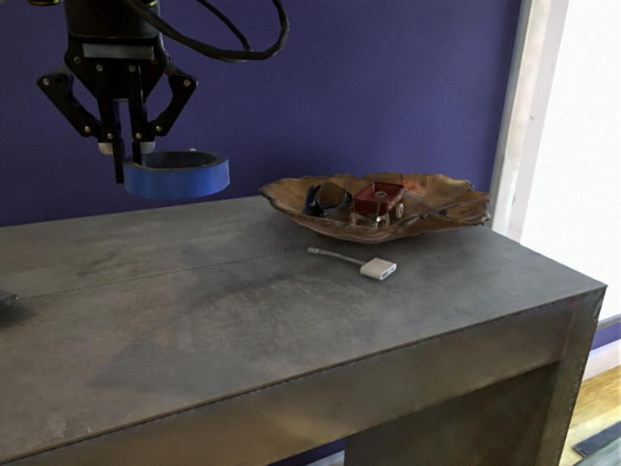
Operator: Please give distance of the blue tape roll at pixel 187,175 from the small white video adapter at pixel 381,268. Use a full sentence.
Robot: The 3D distance between the blue tape roll at pixel 187,175 and the small white video adapter at pixel 381,268 comes to 0.247m.
Operator: The surface at 295,429 from the surface at 94,311, distance? Use a full sentence.
Robot: The Euclidean distance from the surface at 295,429 to the surface at 94,311 measures 0.224m.
Operator: I wonder if the small white video adapter at pixel 381,268 is further away from the camera than the blue tape roll at pixel 187,175.
Robot: yep
Operator: Can you see whether the surface at 295,429 or the surface at 534,406 is farther from the camera? Use a full sentence.
Robot: Given the surface at 295,429 and the surface at 534,406, the farther one from the lens is the surface at 534,406.
Operator: What's the camera's distance to the surface at 298,201? Tell me briefly.
Robot: The surface at 298,201 lies at roughly 0.746m from the camera.
Operator: Where along the depth axis is the surface at 94,311, counting from the camera? Tell me briefly.
Robot: The camera is separated from the surface at 94,311 by 0.501m.
Operator: Please compute the straight-line distance between the surface at 399,368 and the surface at 55,358. Tell me briefly.
Robot: Straight-line distance, the surface at 399,368 to the surface at 55,358: 0.294m.
